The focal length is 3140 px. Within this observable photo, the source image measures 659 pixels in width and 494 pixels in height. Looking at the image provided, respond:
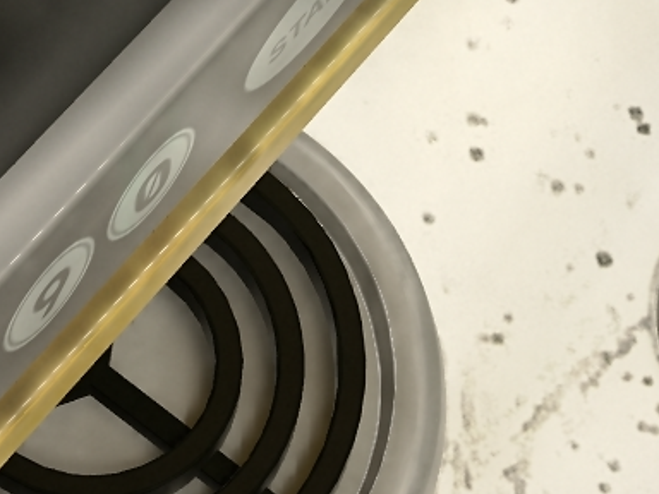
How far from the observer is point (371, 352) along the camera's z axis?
60.2cm

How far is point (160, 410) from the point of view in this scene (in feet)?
1.927

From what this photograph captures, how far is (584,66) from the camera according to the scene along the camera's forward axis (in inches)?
25.15

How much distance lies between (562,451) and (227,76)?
28.8 centimetres

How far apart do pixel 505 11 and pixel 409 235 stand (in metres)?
0.055

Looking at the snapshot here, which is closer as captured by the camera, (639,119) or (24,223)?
(24,223)

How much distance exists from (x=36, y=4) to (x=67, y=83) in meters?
0.022

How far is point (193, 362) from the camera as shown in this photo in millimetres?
598

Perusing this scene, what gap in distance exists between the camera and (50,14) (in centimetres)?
29.2

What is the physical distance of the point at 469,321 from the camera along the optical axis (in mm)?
613

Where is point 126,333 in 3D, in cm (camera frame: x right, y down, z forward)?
(-3.9, 1.7, 59.9)

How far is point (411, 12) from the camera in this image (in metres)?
0.640

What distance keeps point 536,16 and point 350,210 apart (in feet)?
0.213

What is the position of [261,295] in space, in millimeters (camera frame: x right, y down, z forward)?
(-13, 9, 594)

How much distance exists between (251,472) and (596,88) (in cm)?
11.7

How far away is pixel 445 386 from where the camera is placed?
0.605 meters

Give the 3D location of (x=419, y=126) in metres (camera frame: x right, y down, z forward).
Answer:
(0.018, -0.024, 0.630)

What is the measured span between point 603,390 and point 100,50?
312mm

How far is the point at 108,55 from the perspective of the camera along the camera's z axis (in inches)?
12.35
